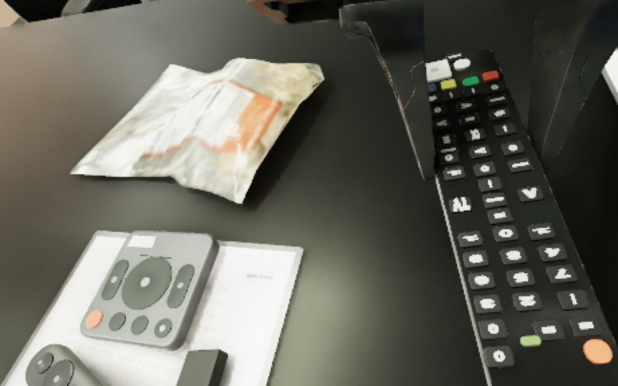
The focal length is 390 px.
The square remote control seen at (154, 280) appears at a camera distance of 27.9 centimeters.
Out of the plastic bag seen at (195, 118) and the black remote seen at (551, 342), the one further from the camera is the plastic bag.
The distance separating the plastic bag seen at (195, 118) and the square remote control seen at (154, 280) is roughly 13.5 centimeters.
